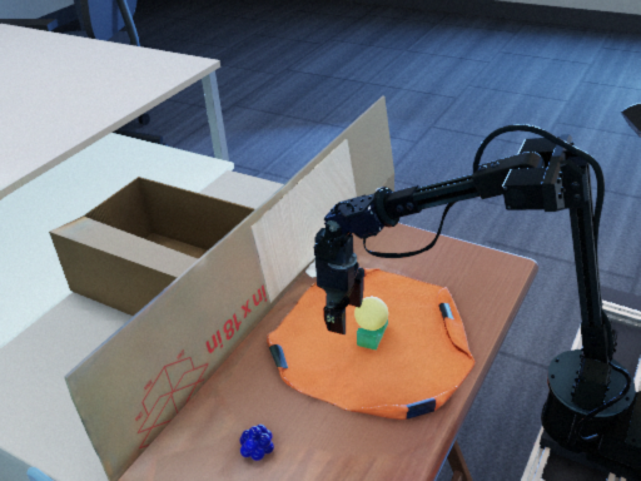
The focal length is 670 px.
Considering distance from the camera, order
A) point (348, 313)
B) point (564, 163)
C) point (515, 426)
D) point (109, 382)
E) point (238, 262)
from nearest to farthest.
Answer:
point (564, 163) → point (109, 382) → point (238, 262) → point (348, 313) → point (515, 426)

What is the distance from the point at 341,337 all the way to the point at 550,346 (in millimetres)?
1124

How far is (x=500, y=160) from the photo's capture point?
2.320 feet

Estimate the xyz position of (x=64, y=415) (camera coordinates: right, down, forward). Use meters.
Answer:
(-0.412, 0.281, 1.086)

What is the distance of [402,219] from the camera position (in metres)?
2.504

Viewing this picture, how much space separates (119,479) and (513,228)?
6.118ft

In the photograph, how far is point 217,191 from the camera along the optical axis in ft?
5.313

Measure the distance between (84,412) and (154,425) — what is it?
0.422 ft

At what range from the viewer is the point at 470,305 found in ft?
3.519

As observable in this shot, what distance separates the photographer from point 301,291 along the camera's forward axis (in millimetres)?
1124

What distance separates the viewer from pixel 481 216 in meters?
2.494

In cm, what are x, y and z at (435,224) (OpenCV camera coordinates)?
(41.9, -5.7, 246.6)

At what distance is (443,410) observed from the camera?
35.72 inches

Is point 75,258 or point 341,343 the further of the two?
point 75,258

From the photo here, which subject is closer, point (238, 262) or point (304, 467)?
point (304, 467)

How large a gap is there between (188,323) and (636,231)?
76.22 inches

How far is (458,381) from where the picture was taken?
945 millimetres

